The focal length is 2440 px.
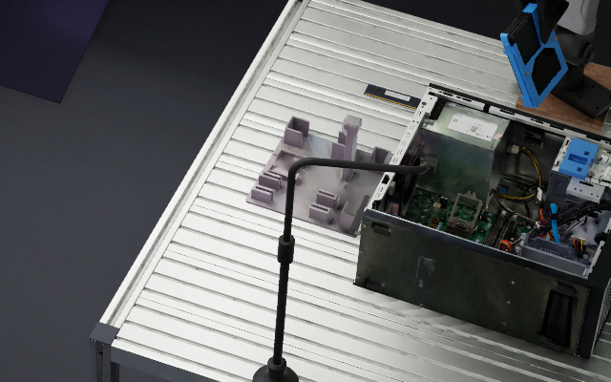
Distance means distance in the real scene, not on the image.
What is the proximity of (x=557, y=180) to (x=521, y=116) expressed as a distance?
0.464 feet

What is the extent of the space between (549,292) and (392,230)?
280mm

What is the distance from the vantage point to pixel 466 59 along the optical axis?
463.1cm

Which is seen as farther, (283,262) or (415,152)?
(415,152)

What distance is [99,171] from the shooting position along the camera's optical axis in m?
5.421

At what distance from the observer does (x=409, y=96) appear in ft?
14.905

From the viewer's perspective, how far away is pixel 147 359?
13.341ft

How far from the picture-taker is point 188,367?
4.053m

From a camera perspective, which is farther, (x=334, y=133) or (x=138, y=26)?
(x=138, y=26)

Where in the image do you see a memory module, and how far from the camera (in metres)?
(400, 101), 4.534 metres

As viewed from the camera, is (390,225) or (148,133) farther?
(148,133)

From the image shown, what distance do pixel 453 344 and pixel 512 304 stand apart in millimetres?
123

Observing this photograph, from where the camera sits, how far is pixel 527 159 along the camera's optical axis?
434.8 centimetres

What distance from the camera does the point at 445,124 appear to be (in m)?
4.272

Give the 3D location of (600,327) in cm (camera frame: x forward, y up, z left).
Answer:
(415.1, -23.2, -50.3)

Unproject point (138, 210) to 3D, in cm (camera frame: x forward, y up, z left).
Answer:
(534.3, -4.3, 36.5)

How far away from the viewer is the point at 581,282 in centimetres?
400.7

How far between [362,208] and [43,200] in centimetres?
136.4
